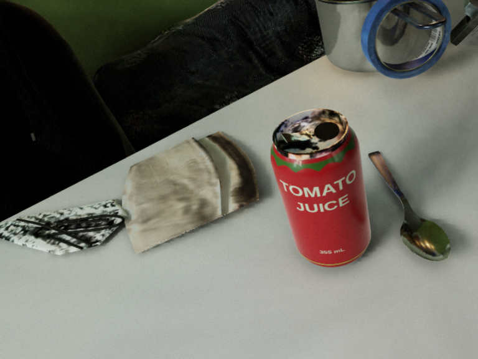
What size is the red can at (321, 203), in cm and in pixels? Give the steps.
Physical size ≈ 12.9 cm
Edge pixels: (309, 109), (330, 267)
Size in the image = √((330 − 309)² + (267 − 109)²) = 159 px
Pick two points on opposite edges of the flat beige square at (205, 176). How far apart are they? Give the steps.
Physical size ≈ 15.2 cm
Edge pixels: (127, 212), (248, 158)
Size in the image = √((248 − 127)² + (212 − 158)²) = 133 px
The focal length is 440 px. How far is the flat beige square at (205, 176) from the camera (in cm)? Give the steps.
Depth = focal length × physical size / size in the image = 440 × 15.2 / 133 = 50.3 cm
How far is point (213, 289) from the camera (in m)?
0.39
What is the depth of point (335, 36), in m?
0.58
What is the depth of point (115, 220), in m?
0.49
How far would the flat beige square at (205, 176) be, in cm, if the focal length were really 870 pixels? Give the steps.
Depth = focal length × physical size / size in the image = 870 × 15.2 / 133 = 99.4 cm
